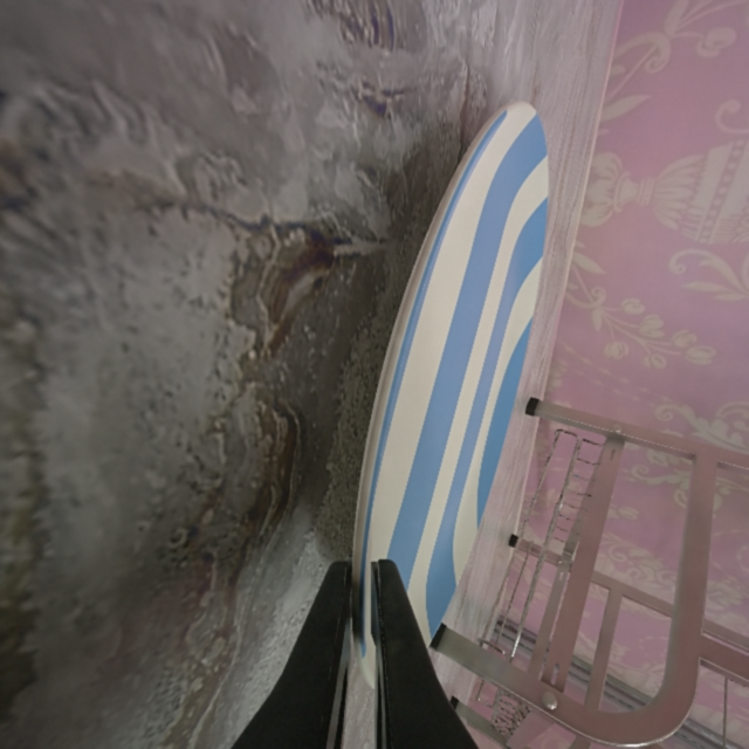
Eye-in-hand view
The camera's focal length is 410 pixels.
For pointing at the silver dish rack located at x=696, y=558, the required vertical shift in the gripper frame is down.
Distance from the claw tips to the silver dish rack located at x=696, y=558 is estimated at 306 millimeters.
